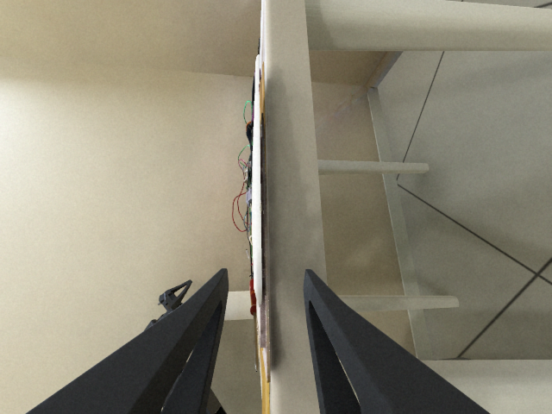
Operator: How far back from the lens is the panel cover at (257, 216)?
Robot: 11.5 centimeters.
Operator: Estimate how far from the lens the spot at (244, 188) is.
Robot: 93.3 centimeters.
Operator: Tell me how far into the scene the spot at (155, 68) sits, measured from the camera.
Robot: 105.6 centimeters.
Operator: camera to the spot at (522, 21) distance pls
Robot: 29.8 centimeters.
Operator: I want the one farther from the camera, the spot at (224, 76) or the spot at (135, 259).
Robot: The spot at (224, 76).
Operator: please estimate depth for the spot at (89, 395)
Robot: 3.7 centimeters.
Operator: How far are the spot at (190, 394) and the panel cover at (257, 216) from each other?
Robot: 7.8 centimeters.
